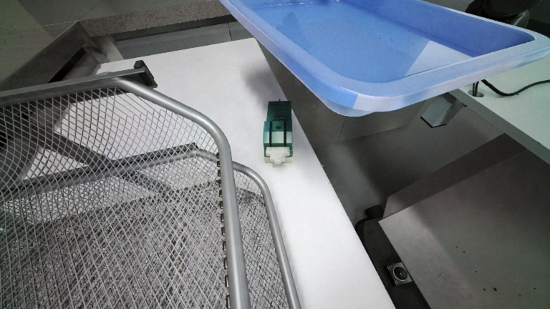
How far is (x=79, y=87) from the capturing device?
8.3 centimetres

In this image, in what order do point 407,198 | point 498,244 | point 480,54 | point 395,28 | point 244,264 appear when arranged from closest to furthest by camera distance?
1. point 244,264
2. point 480,54
3. point 395,28
4. point 498,244
5. point 407,198

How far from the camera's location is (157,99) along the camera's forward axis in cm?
9.1

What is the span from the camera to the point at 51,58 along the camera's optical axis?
14.93 inches

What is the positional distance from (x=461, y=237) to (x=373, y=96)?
809mm

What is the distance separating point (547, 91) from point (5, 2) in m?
1.637

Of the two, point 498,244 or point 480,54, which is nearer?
point 480,54

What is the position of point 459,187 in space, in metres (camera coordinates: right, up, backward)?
(0.627, -0.111, -0.614)

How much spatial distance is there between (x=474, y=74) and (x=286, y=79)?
0.713 m

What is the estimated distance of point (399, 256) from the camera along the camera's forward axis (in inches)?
28.99

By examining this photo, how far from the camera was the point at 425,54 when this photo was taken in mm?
209

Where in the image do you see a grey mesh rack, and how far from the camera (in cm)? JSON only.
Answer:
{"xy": [141, 78], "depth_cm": 8.8}

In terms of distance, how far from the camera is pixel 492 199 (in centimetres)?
55.1

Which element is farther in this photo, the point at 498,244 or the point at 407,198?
the point at 407,198

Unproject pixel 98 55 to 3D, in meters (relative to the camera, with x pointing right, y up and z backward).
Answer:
(-0.522, 0.293, -0.534)

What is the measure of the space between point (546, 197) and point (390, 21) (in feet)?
2.143

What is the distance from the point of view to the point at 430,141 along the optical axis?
4.007 ft

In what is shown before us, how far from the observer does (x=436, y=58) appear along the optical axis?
0.204 meters
